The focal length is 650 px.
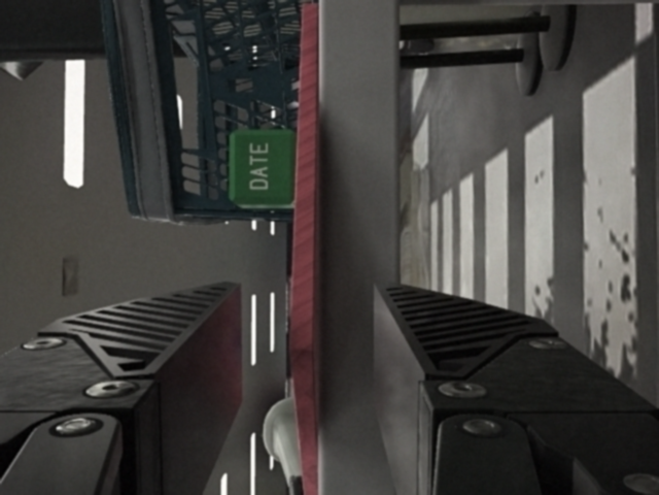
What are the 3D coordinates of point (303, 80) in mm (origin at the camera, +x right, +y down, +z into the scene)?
(-7, -46, 181)

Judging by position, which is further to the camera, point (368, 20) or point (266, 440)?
point (266, 440)

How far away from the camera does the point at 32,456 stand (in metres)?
0.055

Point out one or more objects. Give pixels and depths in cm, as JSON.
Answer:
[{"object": "dark teal crate", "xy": [157, 111], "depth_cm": 49.7}]

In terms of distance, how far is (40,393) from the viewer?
0.072 metres

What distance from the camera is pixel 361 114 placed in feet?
0.578

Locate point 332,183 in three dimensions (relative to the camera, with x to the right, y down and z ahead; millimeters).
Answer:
(1, -17, 176)

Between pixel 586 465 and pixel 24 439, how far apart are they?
50 mm

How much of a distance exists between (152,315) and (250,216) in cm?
39.5

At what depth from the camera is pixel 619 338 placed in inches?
73.38

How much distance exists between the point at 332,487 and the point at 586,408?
0.392 feet

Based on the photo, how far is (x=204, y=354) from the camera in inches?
4.14

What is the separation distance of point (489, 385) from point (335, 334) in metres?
0.102

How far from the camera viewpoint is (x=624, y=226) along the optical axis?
182.9cm

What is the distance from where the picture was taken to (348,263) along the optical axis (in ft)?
0.575

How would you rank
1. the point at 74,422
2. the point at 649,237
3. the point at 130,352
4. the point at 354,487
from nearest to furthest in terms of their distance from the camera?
the point at 74,422 < the point at 130,352 < the point at 354,487 < the point at 649,237

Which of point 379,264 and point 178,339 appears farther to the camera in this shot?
point 379,264

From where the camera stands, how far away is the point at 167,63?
49.9 centimetres
